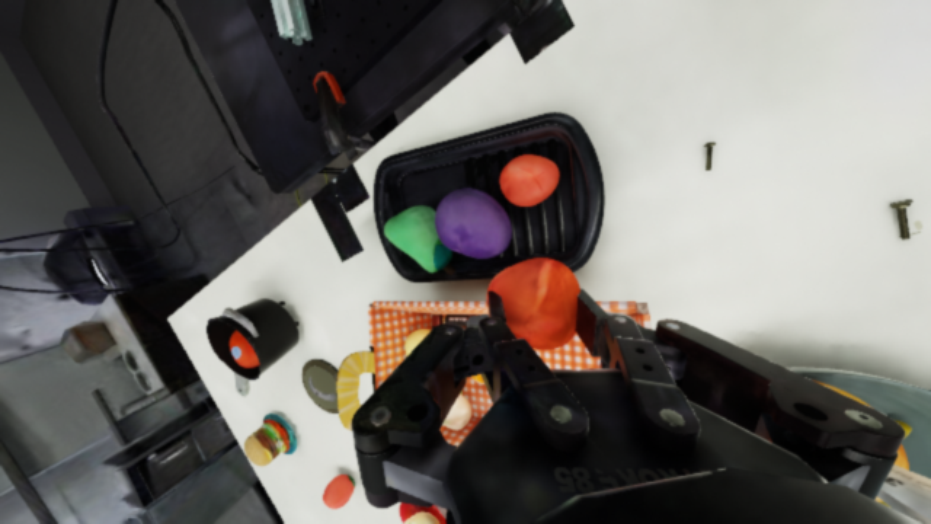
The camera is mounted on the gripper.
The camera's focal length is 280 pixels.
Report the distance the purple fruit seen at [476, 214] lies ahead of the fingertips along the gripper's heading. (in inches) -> 4.3 inches
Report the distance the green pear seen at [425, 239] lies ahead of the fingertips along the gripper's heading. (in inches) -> 5.5 inches
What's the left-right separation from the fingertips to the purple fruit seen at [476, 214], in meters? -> 0.035 meters left
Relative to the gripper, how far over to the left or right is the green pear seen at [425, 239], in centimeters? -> 9.0 centimeters left
